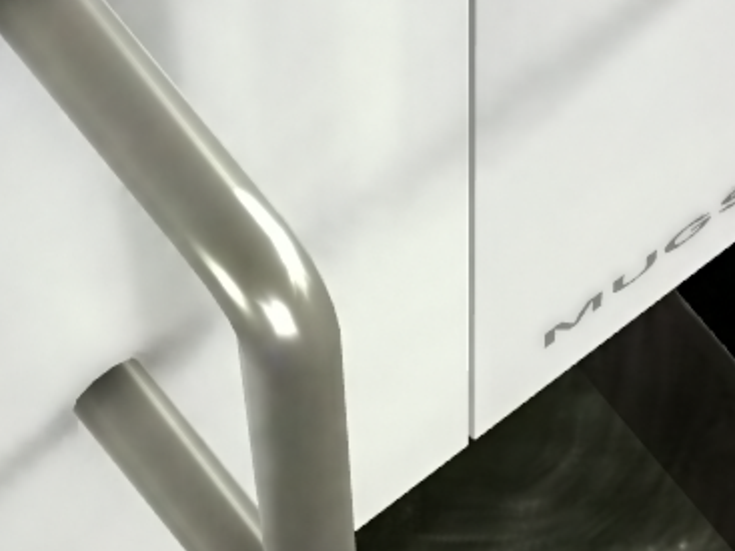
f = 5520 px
does the surface at (295, 357) sit further than 60 cm away from the lens -> No
Depth estimate for the surface at (609, 251), please. I need it in cm. A rough figure will do. Number only. -> 57
Give the depth of the surface at (63, 167) relative to the camera. I need it in cm. A rough figure will do. Number only. -> 44
